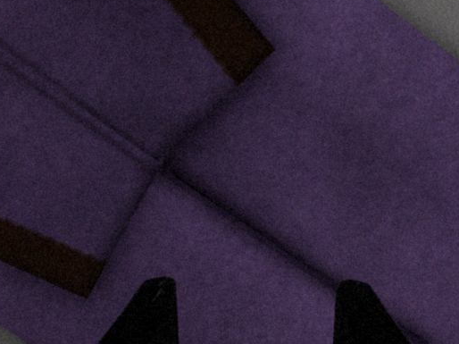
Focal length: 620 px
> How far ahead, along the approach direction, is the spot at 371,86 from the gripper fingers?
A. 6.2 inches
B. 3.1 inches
B
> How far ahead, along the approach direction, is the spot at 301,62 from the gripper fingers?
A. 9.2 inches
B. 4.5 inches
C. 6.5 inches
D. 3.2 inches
D
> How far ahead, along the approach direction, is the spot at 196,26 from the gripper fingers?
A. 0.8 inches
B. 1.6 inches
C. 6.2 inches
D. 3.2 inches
D
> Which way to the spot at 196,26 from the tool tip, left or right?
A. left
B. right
A
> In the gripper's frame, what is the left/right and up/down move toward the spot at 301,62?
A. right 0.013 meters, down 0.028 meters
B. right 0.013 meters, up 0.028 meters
B
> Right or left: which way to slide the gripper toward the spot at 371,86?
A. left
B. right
B
